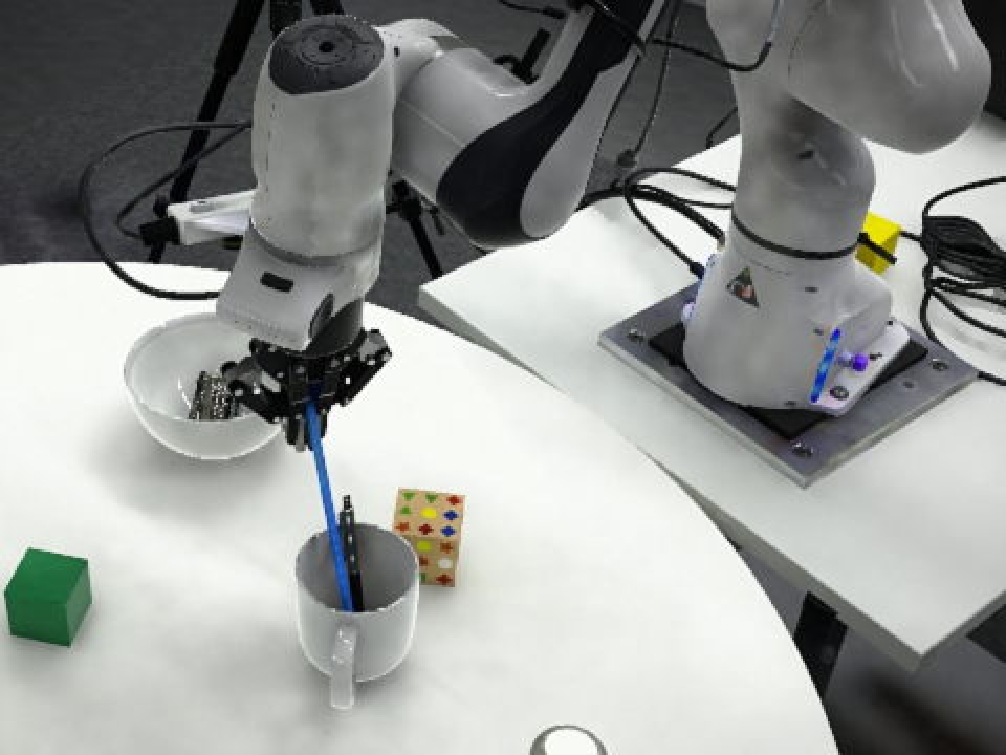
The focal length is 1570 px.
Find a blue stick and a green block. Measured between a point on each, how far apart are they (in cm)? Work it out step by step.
Blue stick: pixel (325, 483), depth ≈ 115.6 cm
Green block: pixel (36, 602), depth ≈ 118.2 cm
Offset across the image ≈ 23.6 cm
Depth offset = 118.2 - 115.6 = 2.6 cm
Total distance = √(offset across the image² + depth offset²) = √(23.6² + 2.6²) = 23.7 cm
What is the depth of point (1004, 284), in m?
1.590
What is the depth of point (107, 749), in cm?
113.4
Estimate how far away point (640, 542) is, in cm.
130.9
